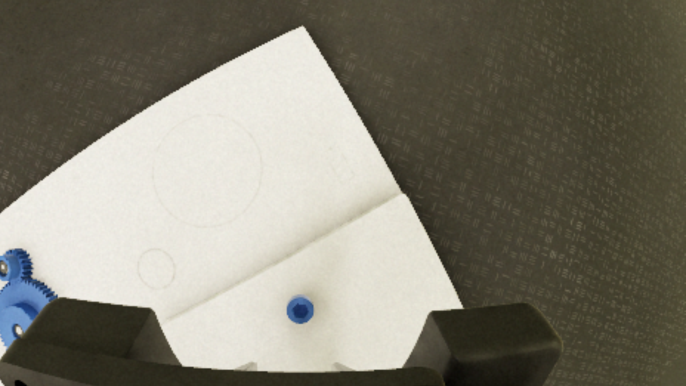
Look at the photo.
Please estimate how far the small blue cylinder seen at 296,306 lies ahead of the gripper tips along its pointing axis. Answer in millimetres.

30 millimetres.

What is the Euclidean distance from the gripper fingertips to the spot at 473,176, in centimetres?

15.0 centimetres.

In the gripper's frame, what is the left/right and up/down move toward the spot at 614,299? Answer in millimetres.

The gripper should go 243 millimetres right and 29 millimetres down.

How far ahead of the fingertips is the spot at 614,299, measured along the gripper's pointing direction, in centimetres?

5.0 centimetres.

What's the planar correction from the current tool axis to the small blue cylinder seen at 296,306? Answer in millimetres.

1 millimetre right, then 12 millimetres up.

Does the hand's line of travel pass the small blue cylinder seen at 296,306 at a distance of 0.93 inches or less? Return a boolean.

True

